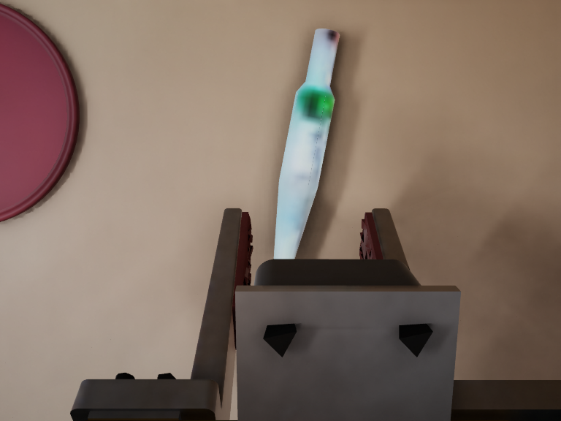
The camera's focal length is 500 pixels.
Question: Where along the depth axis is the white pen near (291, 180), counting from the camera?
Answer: Roughly 19.6 cm.

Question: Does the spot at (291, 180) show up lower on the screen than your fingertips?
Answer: No.

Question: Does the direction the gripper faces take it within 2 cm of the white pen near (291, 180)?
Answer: Yes.

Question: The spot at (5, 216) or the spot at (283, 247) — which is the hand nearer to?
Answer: The spot at (283, 247).

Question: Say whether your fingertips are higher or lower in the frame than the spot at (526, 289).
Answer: Higher.

